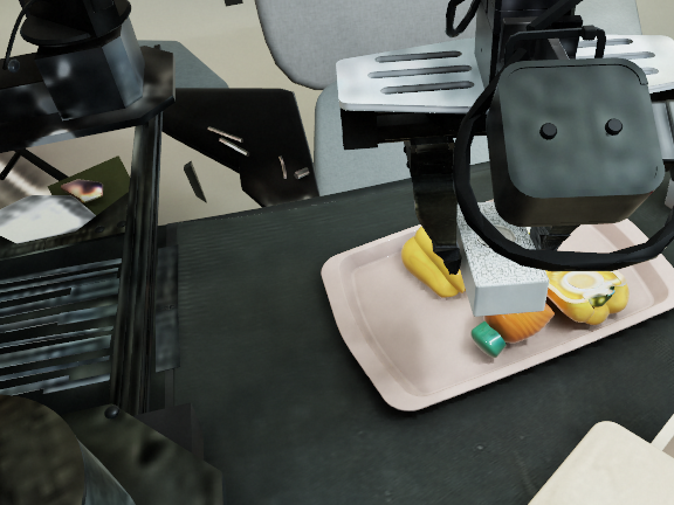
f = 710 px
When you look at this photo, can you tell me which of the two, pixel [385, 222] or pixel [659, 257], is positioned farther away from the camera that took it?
Pixel [385, 222].
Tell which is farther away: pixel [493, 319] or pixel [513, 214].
Pixel [493, 319].
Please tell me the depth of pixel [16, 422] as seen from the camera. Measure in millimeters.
313 millimeters.
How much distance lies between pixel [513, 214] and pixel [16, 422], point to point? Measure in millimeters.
231 millimeters.
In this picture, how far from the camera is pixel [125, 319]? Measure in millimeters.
493 millimeters.
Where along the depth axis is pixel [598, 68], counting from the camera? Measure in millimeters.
221 millimeters.
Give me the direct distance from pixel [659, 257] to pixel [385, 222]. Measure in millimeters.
201 millimeters.
